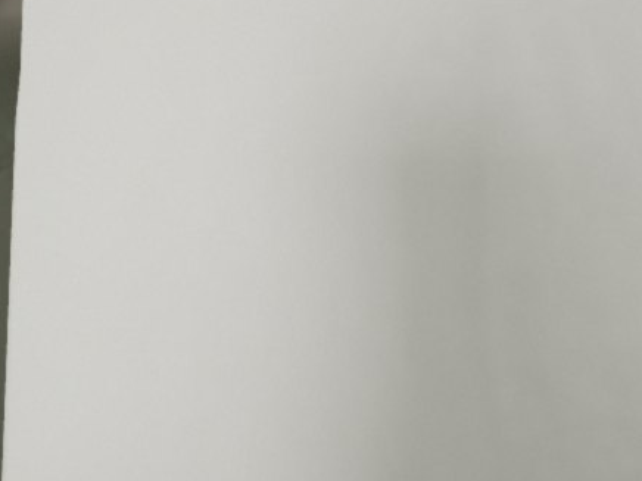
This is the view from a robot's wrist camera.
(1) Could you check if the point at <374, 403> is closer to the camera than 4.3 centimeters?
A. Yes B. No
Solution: B
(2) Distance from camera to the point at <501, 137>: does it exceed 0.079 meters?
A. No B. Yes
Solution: B
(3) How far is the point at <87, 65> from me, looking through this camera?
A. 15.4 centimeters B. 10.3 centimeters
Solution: B
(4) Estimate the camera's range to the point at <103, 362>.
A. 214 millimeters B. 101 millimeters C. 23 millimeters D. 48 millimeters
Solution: B
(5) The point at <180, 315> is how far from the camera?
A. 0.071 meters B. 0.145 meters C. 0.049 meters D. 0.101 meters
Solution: D
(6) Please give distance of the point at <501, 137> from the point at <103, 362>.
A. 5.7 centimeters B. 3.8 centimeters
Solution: A
